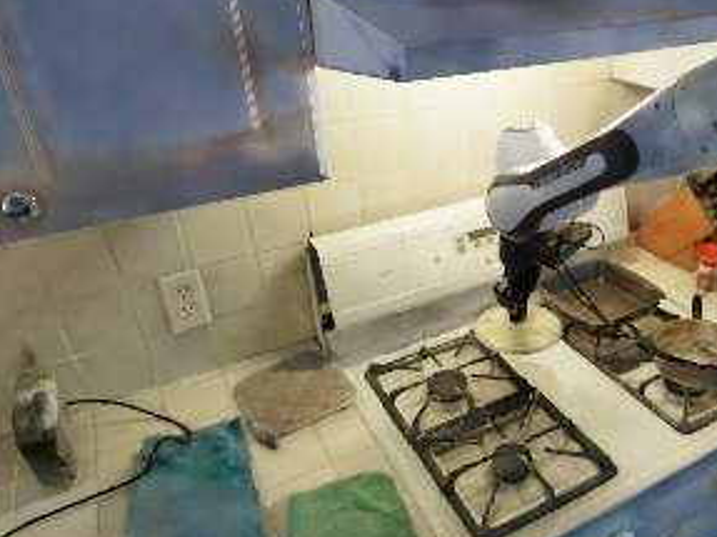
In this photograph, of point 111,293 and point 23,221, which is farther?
point 111,293

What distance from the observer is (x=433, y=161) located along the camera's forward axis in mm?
1223

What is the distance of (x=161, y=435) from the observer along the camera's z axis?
3.581 feet

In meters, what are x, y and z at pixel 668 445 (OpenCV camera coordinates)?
(0.518, 0.298, 0.901)

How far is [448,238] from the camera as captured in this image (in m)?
1.188

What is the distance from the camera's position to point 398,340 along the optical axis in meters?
1.270

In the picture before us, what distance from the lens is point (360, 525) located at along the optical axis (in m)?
0.860

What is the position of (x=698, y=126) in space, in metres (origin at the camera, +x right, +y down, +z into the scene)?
(0.354, -0.149, 0.557)

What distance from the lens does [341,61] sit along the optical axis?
72.0 centimetres

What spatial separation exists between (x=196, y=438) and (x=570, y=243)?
2.325 feet

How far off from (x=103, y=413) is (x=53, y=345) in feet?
0.499

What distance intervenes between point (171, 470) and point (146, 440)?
98mm

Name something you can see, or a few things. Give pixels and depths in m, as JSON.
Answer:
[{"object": "green cloth", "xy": [373, 520], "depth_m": 0.864}, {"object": "blue cloth", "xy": [198, 510], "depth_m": 0.934}]

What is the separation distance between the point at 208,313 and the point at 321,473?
1.293ft

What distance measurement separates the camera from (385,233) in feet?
3.768

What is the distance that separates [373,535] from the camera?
0.843 meters

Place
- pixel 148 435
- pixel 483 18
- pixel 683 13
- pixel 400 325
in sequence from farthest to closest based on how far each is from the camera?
pixel 400 325 > pixel 148 435 > pixel 683 13 > pixel 483 18

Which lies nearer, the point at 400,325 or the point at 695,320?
the point at 695,320
